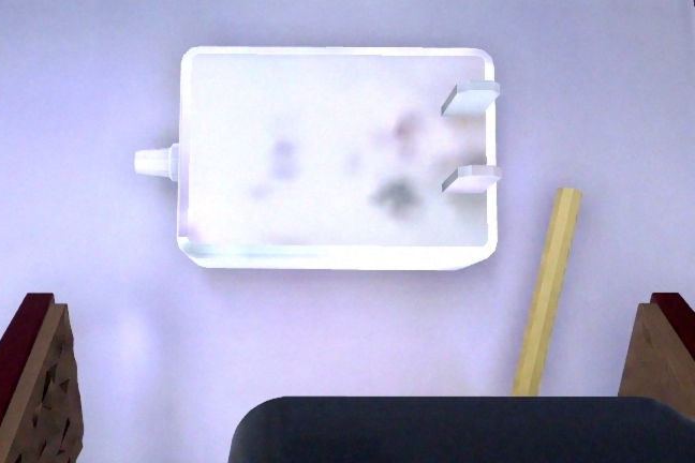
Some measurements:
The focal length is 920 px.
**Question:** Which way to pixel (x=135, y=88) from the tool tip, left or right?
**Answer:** The side of the gripper that pixel (x=135, y=88) is on is the left.

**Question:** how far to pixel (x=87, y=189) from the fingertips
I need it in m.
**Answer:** Pixel (x=87, y=189) sits 0.073 meters from the gripper's fingertips.

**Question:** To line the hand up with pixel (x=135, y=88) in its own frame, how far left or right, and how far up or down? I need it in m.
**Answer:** The sideways and vertical offset from the gripper's axis to pixel (x=135, y=88) is 0.038 meters to the left and 0.016 meters up.

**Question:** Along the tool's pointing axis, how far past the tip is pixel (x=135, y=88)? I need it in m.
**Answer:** Projected onto the approach axis, the distance from the fingertips to pixel (x=135, y=88) comes to 0.068 meters.

